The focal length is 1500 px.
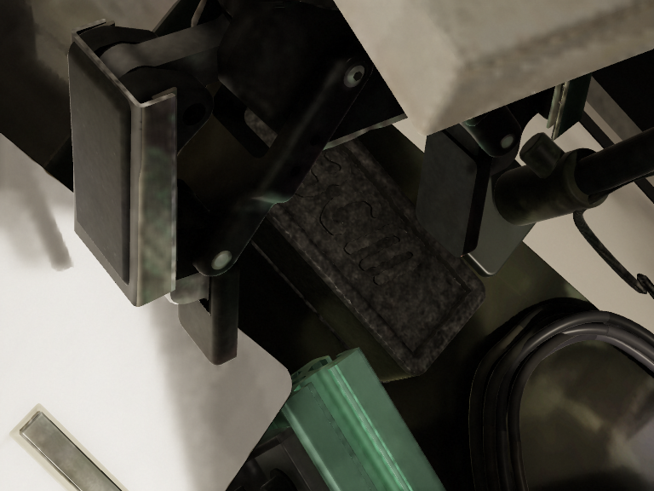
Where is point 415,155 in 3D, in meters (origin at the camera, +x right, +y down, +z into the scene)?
(0.036, -0.037, 0.617)

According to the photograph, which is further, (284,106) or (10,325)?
(10,325)

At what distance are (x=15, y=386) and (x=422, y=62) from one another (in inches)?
10.77

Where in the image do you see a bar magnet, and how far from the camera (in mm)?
(48, 455), 469 mm

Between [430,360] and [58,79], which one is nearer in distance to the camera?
[430,360]

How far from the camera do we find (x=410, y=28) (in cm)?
23.5

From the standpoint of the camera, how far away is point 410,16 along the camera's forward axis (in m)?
0.23

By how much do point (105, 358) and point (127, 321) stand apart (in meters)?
0.01

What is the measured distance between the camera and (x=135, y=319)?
1.621 ft

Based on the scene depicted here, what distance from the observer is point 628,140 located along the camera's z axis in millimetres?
563

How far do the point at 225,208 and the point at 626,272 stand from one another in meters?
0.31

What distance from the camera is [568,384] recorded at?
630mm

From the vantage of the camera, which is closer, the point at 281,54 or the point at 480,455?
the point at 281,54

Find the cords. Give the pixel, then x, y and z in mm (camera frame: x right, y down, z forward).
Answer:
(501,423), at (69, 70, 591)

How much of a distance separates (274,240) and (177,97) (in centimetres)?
24.1

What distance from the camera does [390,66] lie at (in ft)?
0.80

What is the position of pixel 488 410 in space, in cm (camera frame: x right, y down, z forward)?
(6.3, 6.5, 59.0)

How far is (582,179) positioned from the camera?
1.901 ft

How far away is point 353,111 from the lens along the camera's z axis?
0.36 m
